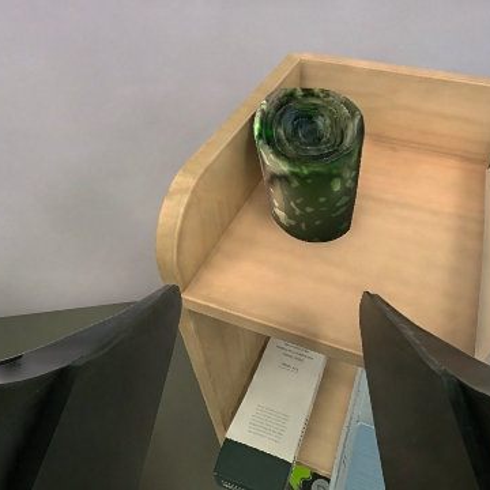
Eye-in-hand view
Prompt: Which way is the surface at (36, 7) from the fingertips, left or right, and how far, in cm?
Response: About 24.4 centimetres to the left.

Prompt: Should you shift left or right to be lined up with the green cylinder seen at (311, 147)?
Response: Confirmed: right.

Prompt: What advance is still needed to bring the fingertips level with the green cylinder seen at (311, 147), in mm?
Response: The green cylinder seen at (311, 147) is 104 millimetres ahead.

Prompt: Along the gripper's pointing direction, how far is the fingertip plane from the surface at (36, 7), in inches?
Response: About 13.2 inches along the axis.

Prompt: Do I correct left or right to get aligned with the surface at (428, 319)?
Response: Right, I think.

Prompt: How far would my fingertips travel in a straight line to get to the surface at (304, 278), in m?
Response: Approximately 0.075 metres.

